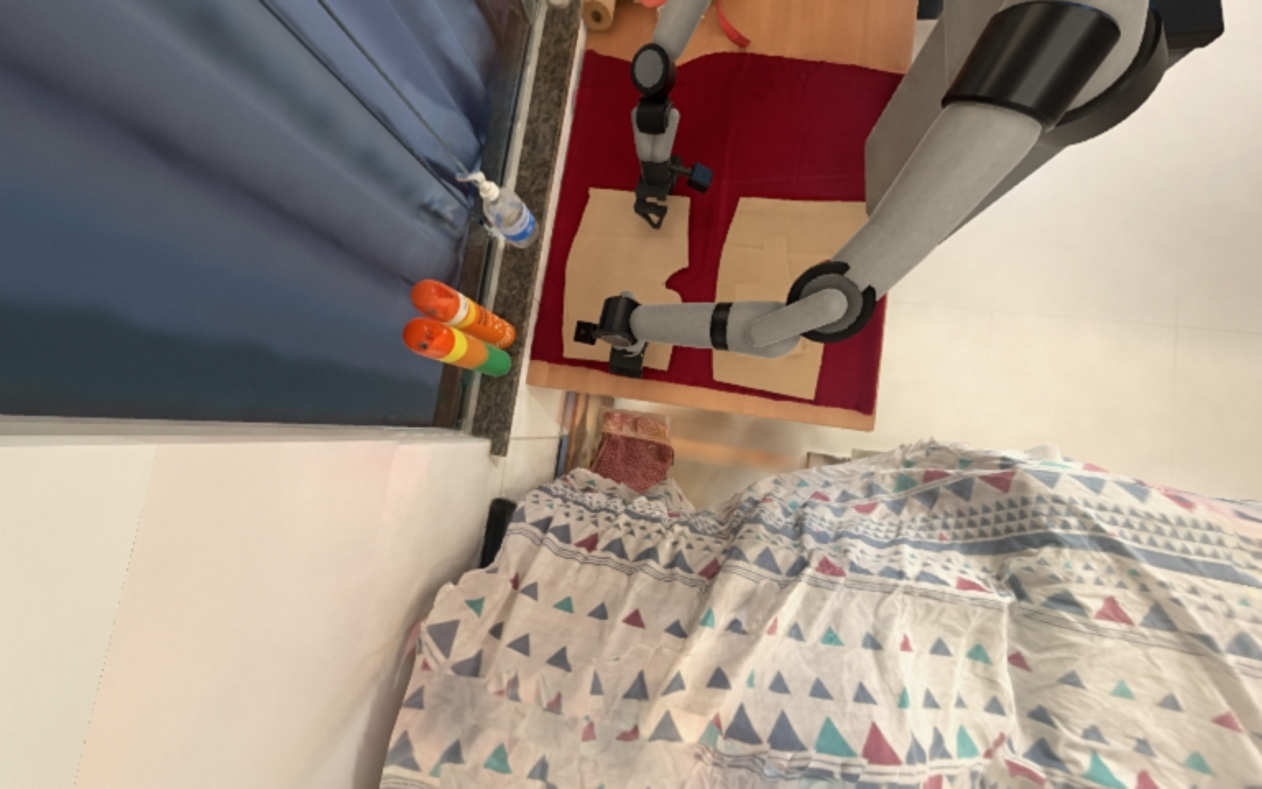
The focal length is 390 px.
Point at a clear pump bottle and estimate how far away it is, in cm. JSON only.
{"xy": [497, 209], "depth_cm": 68.9}
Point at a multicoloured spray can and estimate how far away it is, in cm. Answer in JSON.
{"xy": [474, 357], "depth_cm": 65.8}
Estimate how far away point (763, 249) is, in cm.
83.1
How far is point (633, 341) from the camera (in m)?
0.578
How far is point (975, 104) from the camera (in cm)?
32.1
